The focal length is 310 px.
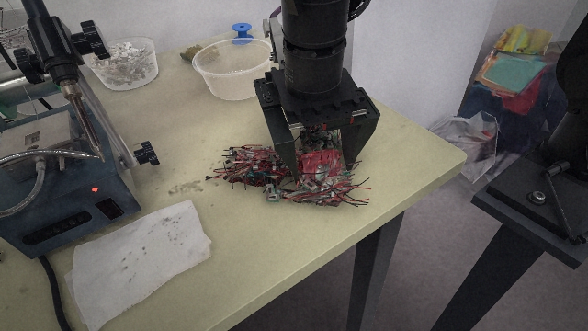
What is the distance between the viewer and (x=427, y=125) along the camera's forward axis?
1121mm

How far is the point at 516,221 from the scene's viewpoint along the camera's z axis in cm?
29.3

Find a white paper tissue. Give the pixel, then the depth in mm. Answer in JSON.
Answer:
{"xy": [120, 281], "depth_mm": 295}

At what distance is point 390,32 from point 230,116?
50.3 centimetres

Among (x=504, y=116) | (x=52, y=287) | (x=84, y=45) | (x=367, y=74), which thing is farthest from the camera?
(x=504, y=116)

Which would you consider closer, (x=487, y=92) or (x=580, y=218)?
(x=580, y=218)

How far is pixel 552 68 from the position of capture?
1533mm

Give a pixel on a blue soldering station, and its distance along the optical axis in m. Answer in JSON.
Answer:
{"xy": [79, 172], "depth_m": 0.313}

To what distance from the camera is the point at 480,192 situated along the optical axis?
32.0 cm

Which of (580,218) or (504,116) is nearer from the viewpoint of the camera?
(580,218)

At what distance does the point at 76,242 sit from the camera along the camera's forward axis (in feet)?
1.099

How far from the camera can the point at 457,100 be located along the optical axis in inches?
44.37

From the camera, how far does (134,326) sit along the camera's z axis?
267mm

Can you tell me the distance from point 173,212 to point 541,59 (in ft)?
6.456

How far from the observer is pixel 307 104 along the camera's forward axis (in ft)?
0.988

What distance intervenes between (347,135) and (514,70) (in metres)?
1.541

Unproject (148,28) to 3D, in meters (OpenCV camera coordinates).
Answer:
(-0.302, -0.283, 0.643)

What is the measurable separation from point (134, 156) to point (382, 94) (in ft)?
2.326

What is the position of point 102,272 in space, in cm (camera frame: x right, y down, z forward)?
(-18.7, 10.5, 30.3)
